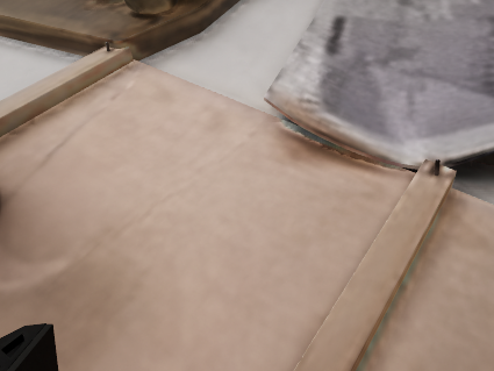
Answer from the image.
1. fingers -> the grey printed paper sheets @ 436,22: lateral, vertical, depth in mm? Write numbers in words.
one hundred thirty-six millimetres right, eighty millimetres up and three hundred forty millimetres forward
2. Lateral shift needed to align the end effector with point 51,161 in mm? Write numbers in words.
one hundred sixty millimetres left
3. What's the along-axis gap between the gripper tips and point 51,161 in mm? Write numbers in words.
one hundred ninety-eight millimetres
